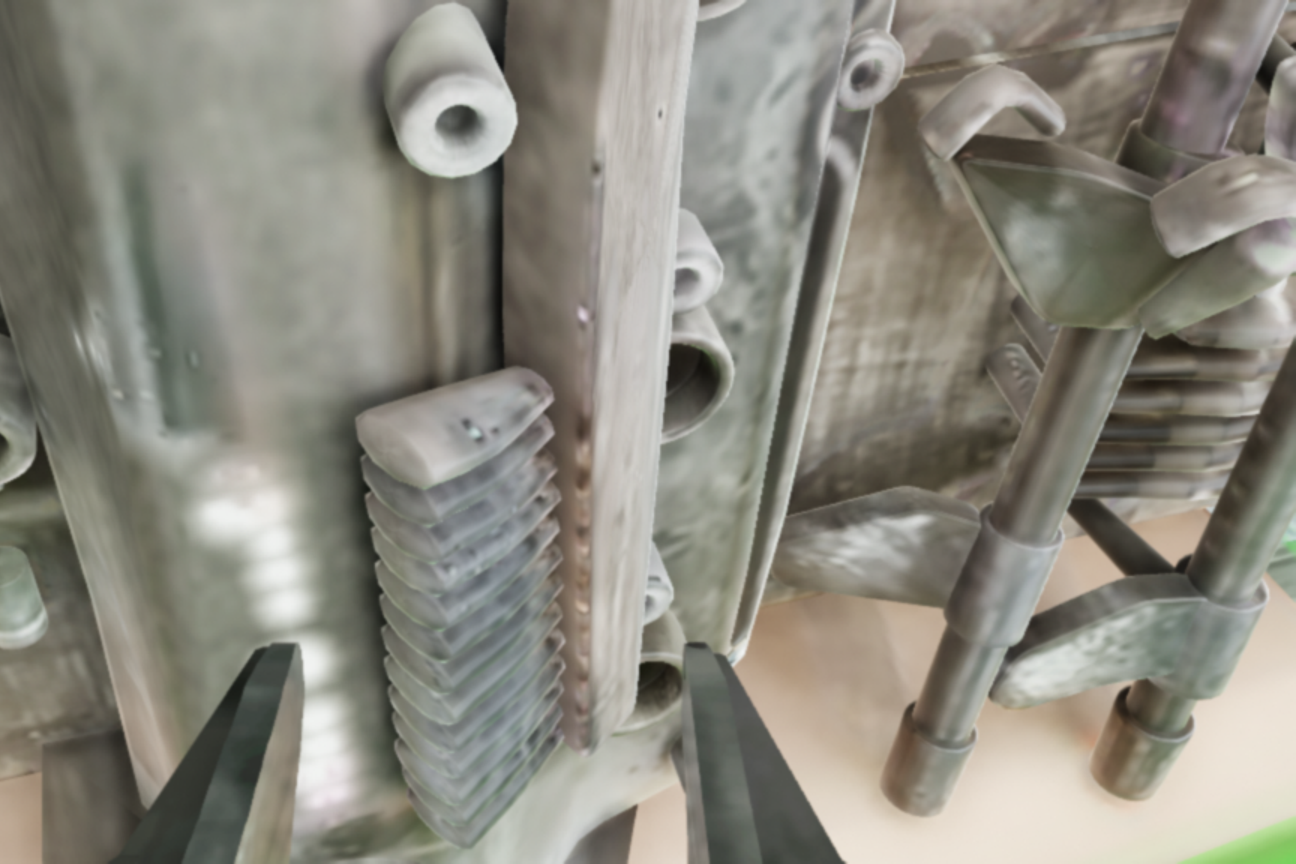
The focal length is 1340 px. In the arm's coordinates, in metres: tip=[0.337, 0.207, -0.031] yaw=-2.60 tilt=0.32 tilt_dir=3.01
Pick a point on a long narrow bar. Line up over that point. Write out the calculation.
Long narrow bar: pixel (549, 447)
Spot straight below the gripper: (380, 272)
Error right in the image ≈ 0.021 m
Error up in the image ≈ -0.031 m
Image right, in the arm's axes = (cos(yaw), sin(yaw)) = (cos(-2.60), sin(-2.60)) = (-0.857, -0.516)
Image up, in the arm's axes = (-sin(yaw), cos(yaw)) = (0.516, -0.857)
Move = error right × image right + error up × image up = 0.021 × (-0.857, -0.516) + (-0.031) × (0.516, -0.857) = (-0.034, 0.016) m
Goal = tip + move = (0.337, 0.207) + (-0.034, 0.016) = (0.303, 0.223) m
Distance to move = √((-0.034)² + 0.016²) = 0.038 m
Lined up before the move (within 0.02 m)? 0.038 ≥ 0.02, so no
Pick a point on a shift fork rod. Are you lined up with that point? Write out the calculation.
Shift fork rod: pixel (1173, 198)
Spot straight below the gripper: (380, 272)
Error right in the image ≈ 0.115 m
Error up in the image ≈ -0.009 m, after correcting for the viewing angle (in raw pixels, the point is above the landing spot)
Image right, in the arm's axes = (cos(yaw), sin(yaw)) = (cos(-2.60), sin(-2.60)) = (-0.857, -0.516)
Image up, in the arm's axes = (-sin(yaw), cos(yaw)) = (0.516, -0.857)
Move = error right × image right + error up × image up = 0.115 × (-0.857, -0.516) + (-0.009) × (0.516, -0.857) = (-0.103, -0.052) m
Goal = tip + move = (0.337, 0.207) + (-0.103, -0.052) = (0.234, 0.155) m
Distance to move = √((-0.103)² + (-0.052)²) = 0.115 m
Lined up (within 0.02 m)? 0.115 ≥ 0.02, so no
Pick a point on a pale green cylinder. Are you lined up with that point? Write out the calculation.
Pale green cylinder: pixel (2, 593)
Spot straight below the gripper: (380, 272)
Error right in the image ≈ -0.073 m
Error up in the image ≈ -0.100 m
Image right, in the arm's axes = (cos(yaw), sin(yaw)) = (cos(-2.60), sin(-2.60)) = (-0.857, -0.516)
Image up, in the arm's axes = (-sin(yaw), cos(yaw)) = (0.516, -0.857)
Move = error right × image right + error up × image up = -0.073 × (-0.857, -0.516) + (-0.100) × (0.516, -0.857) = (0.011, 0.123) m
Goal = tip + move = (0.337, 0.207) + (0.011, 0.123) = (0.348, 0.330) m
Distance to move = √(0.011² + 0.123²) = 0.123 m
Lined up (within 0.02 m)? 0.123 ≥ 0.02, so no
